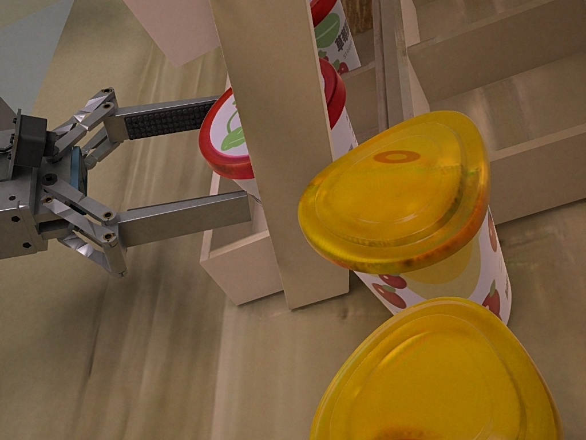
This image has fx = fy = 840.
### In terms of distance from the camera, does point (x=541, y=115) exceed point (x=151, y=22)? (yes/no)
Yes

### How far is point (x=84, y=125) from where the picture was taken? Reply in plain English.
Approximately 56.4 cm.

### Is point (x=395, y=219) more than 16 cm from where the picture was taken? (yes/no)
Yes

